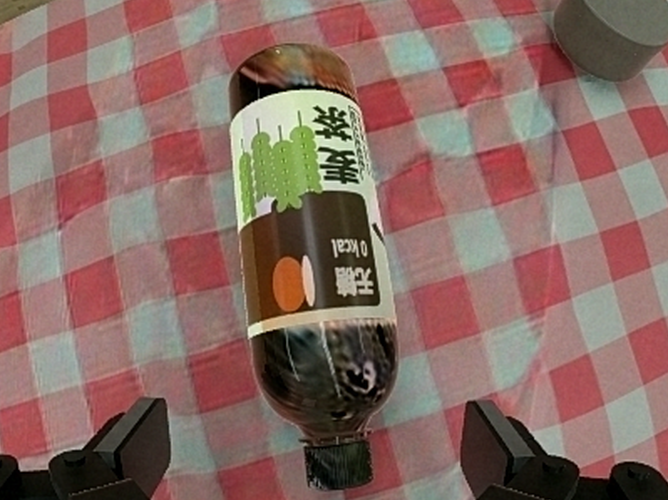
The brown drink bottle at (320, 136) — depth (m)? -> 0.220 meters
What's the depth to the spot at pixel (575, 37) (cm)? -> 29.1 centimeters
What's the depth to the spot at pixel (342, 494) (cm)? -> 24.0 centimeters
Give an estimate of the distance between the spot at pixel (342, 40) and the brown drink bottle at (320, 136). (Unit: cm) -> 12.6 centimeters
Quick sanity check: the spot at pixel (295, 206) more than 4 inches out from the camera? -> yes
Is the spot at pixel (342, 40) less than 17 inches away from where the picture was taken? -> yes
